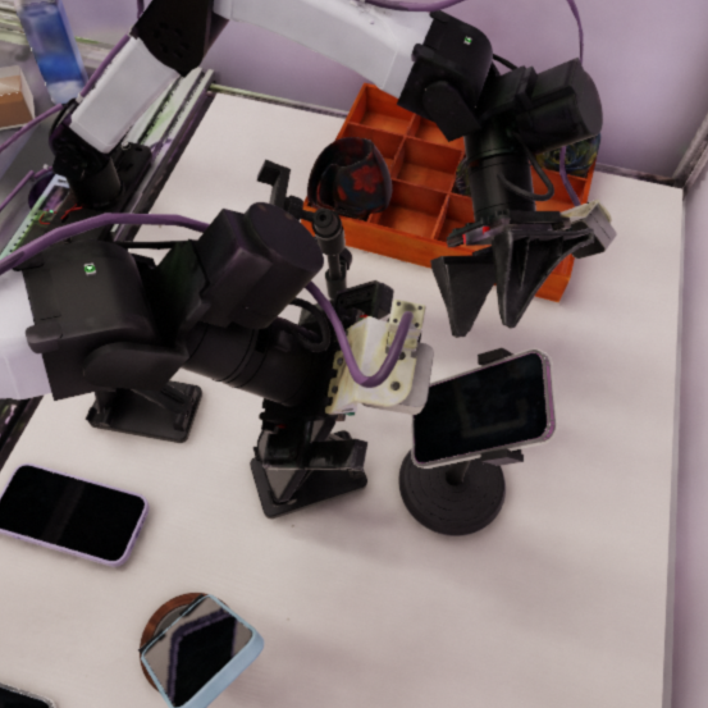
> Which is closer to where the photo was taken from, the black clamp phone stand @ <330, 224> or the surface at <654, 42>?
The black clamp phone stand @ <330, 224>.
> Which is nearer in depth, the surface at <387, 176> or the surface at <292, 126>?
The surface at <387, 176>.
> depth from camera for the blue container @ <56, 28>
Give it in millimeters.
Around 965 mm.
